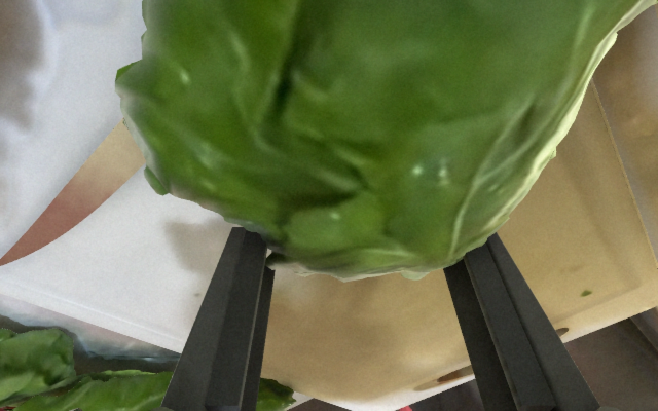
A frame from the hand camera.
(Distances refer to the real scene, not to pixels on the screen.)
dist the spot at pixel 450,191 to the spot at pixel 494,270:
3.5 cm
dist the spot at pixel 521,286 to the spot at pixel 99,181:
15.7 cm
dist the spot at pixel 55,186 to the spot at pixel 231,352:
12.2 cm
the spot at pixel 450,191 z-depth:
8.6 cm
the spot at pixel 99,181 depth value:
14.3 cm
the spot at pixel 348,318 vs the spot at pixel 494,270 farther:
the spot at pixel 348,318
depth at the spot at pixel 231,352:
8.6 cm
